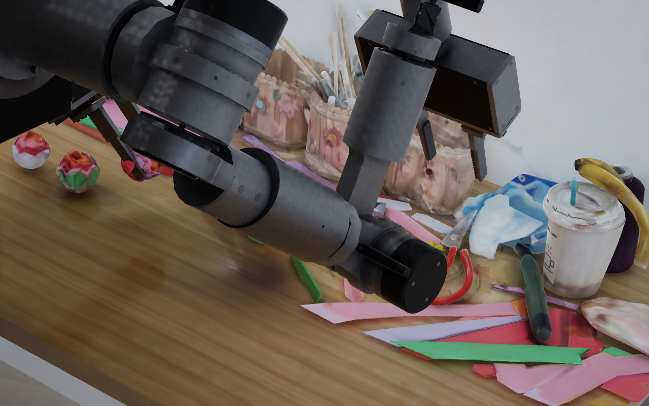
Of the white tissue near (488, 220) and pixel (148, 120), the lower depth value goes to pixel (148, 120).
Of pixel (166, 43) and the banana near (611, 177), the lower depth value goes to pixel (166, 43).
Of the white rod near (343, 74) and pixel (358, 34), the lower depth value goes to pixel (358, 34).
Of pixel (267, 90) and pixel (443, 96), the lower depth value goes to pixel (443, 96).
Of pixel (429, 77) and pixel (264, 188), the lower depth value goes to pixel (264, 188).
